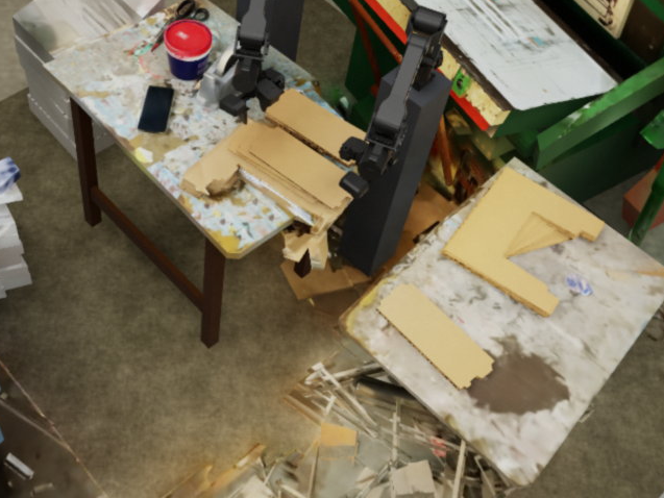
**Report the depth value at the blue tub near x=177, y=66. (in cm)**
259

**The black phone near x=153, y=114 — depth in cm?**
255

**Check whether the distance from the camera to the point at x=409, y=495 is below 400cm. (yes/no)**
yes

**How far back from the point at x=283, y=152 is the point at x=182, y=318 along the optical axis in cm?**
54

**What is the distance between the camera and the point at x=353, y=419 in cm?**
291

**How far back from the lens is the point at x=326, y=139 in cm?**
257

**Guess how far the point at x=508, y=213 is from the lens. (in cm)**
250

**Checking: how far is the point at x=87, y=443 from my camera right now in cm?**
274

